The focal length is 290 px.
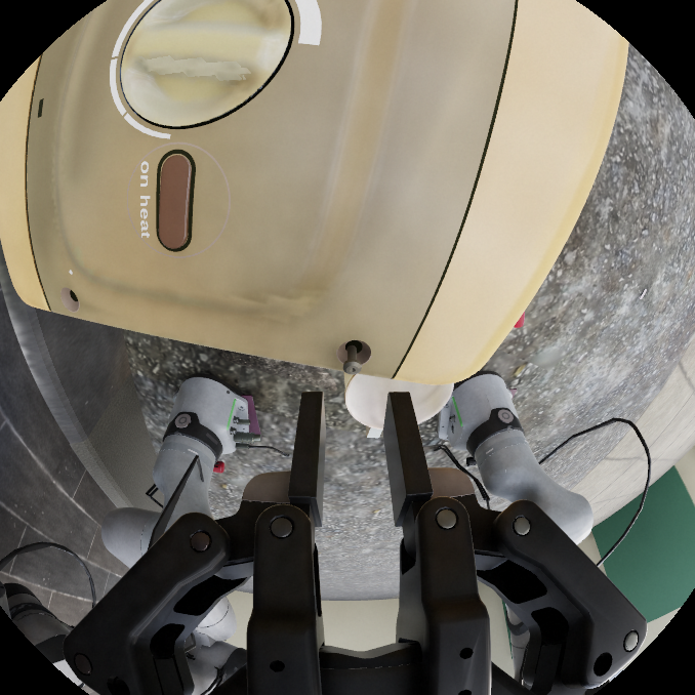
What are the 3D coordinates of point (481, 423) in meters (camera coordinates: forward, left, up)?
(0.514, -0.260, -0.147)

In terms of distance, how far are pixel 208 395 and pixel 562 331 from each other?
30.71 inches

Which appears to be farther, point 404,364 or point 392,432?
point 404,364

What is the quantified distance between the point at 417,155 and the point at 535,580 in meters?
0.124

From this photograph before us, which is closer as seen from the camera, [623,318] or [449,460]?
[623,318]

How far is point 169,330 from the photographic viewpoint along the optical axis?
0.356ft

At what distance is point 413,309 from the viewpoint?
10.5cm

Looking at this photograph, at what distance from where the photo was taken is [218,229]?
77 millimetres

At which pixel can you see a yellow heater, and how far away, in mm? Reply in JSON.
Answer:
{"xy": [526, 206], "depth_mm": 82}

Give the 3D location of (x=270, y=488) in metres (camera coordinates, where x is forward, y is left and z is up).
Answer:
(0.066, 0.019, -0.035)

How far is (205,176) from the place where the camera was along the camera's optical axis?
0.218ft

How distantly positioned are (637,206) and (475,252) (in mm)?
686

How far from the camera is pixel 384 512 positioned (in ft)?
3.455

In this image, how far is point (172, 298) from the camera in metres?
0.095

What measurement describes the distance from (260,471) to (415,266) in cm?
88.6

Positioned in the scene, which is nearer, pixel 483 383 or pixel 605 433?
pixel 483 383

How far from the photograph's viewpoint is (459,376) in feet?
0.438

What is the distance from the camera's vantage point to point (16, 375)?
8.96 inches
